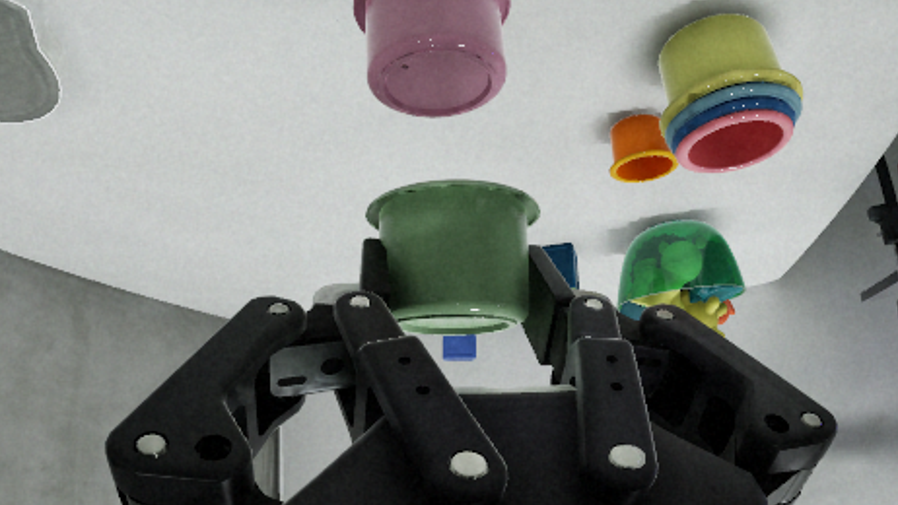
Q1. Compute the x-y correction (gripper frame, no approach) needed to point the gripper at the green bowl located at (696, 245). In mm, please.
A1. 306 mm right, 129 mm down

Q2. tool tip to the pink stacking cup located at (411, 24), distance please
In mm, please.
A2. 78 mm

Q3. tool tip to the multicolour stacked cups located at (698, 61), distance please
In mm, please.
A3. 178 mm

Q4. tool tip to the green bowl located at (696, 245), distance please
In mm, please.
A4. 434 mm

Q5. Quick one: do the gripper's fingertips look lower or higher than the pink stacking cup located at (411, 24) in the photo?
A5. lower

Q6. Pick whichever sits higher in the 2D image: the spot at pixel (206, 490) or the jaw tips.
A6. the jaw tips

